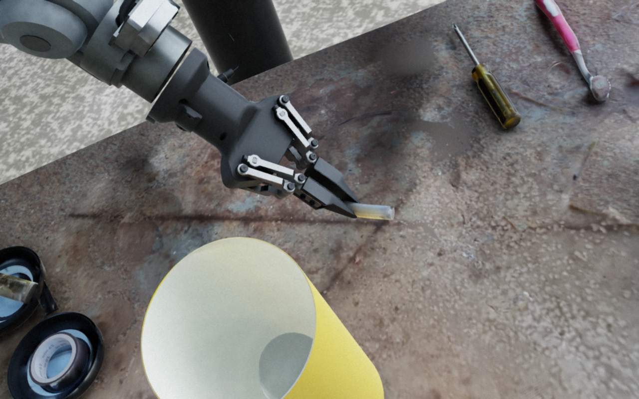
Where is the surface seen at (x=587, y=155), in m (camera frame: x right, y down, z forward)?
(0.263, -0.043, 0.614)

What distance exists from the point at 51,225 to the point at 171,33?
1.187ft

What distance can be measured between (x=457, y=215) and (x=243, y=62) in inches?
20.19

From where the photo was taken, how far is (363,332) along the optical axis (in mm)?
564

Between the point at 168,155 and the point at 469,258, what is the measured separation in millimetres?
384

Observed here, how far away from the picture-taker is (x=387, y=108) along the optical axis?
0.721 meters

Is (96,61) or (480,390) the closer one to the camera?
(96,61)

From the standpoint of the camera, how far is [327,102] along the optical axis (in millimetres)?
748

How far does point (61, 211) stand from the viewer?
75.4 centimetres

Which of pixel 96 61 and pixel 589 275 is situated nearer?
pixel 96 61

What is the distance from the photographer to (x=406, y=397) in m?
0.523

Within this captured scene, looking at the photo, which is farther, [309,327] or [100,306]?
[100,306]

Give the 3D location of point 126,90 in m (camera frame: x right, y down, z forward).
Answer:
(-0.685, -0.388, 2.212)

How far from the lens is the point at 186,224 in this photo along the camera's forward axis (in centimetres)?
69.0

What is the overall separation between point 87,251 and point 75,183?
11.3 centimetres

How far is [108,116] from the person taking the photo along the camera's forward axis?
2149 millimetres

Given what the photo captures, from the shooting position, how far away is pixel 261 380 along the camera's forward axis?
417 mm
